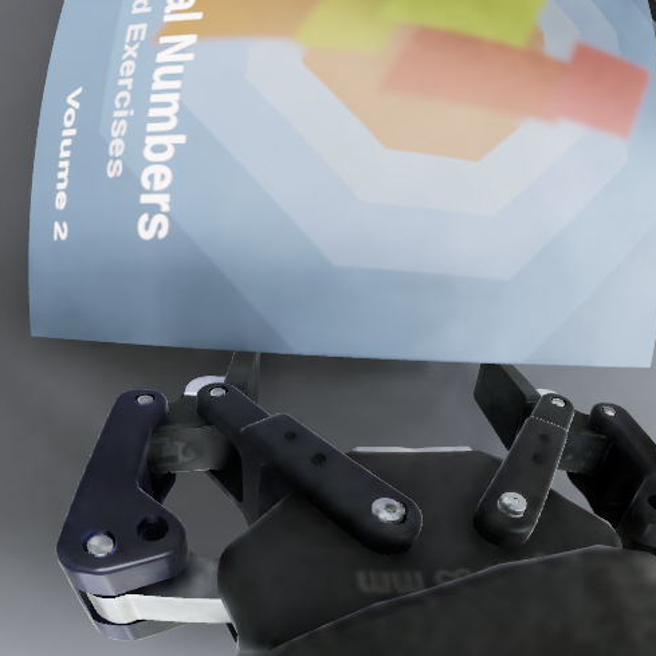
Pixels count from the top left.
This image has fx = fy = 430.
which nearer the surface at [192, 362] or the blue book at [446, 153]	The blue book at [446, 153]
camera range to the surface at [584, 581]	33 mm
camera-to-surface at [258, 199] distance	122 mm
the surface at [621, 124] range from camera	122 mm
